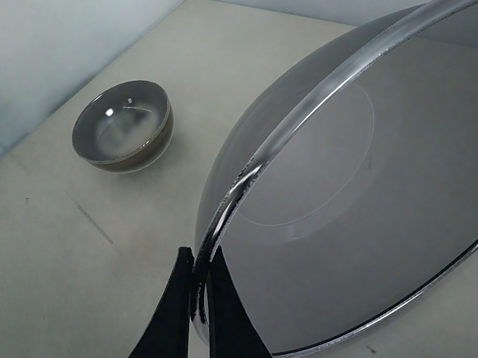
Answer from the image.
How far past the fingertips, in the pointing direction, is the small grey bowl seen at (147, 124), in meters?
0.266 m
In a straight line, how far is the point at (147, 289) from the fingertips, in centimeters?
18.9 cm
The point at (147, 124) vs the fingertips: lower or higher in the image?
Higher
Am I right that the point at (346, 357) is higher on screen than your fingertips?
No
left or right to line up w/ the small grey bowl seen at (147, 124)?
Left
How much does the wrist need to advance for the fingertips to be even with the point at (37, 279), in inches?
4.6 in
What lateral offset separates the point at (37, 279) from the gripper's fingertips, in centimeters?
Left by 20.2 cm
